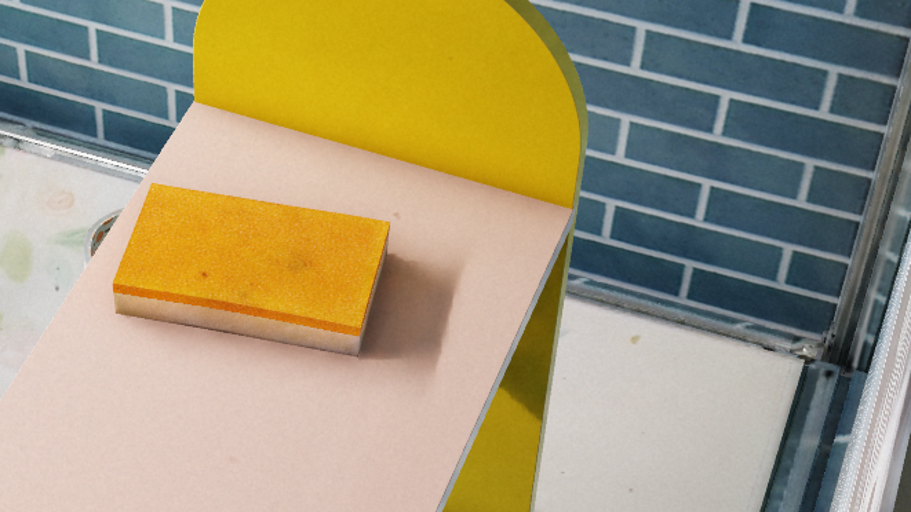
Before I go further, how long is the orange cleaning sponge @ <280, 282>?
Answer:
4.6 inches
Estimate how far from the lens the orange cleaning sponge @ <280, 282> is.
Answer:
40.2 inches
